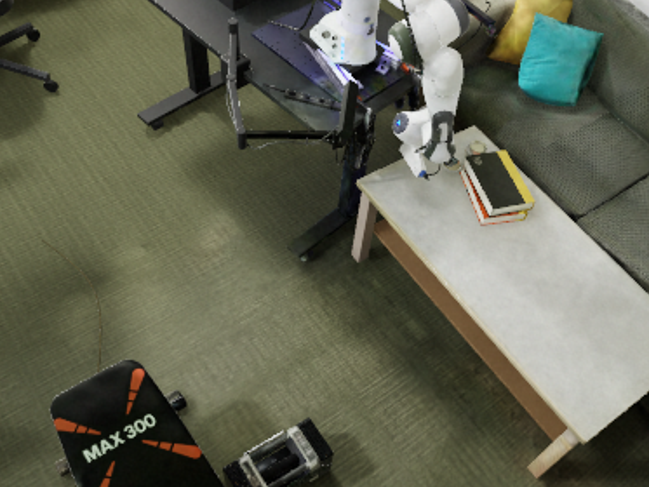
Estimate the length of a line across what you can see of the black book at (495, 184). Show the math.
True span: about 16.4 cm
Opposite edges: (477, 193), (518, 173)
Span in pixels = sqrt((518 - 477)^2 + (193 - 173)^2) = 46 px
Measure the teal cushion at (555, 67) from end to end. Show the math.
True span: about 31.0 cm
Opposite edges: (544, 104), (569, 24)
Span in pixels = sqrt((569 - 544)^2 + (104 - 24)^2) = 84 px
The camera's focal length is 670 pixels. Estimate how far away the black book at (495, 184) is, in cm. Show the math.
Distance = focal length * true span / span in pixels = 670 * 16.4 / 46 = 238.9 cm
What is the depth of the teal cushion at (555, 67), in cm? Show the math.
Distance = focal length * true span / span in pixels = 670 * 31.0 / 84 = 247.3 cm
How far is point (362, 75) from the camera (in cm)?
215.6
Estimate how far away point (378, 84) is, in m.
2.144
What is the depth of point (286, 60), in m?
2.145
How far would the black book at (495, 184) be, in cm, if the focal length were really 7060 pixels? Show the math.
Distance = focal length * true span / span in pixels = 7060 * 16.4 / 46 = 2517.0 cm
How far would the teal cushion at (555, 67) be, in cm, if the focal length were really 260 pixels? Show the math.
Distance = focal length * true span / span in pixels = 260 * 31.0 / 84 = 96.0 cm
